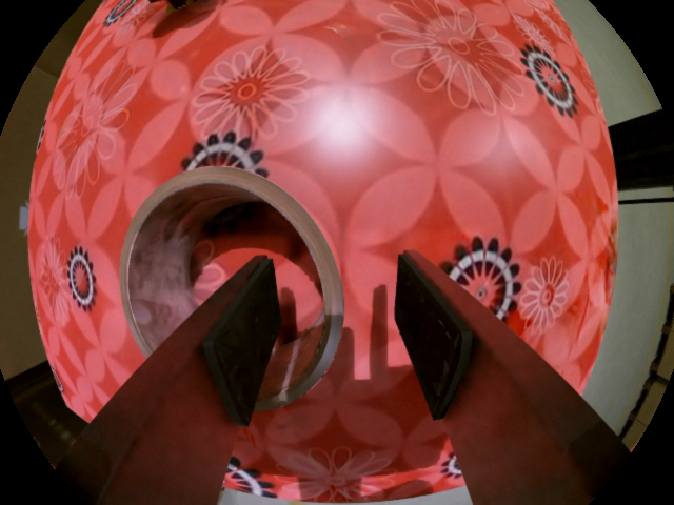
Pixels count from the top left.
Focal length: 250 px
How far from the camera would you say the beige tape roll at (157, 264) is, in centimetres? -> 8.7 centimetres
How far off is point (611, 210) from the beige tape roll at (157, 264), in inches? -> 12.6 inches
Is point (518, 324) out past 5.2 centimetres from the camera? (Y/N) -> Y
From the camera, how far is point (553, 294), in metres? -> 0.119 metres
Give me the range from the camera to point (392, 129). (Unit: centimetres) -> 11.1 centimetres
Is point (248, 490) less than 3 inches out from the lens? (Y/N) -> N
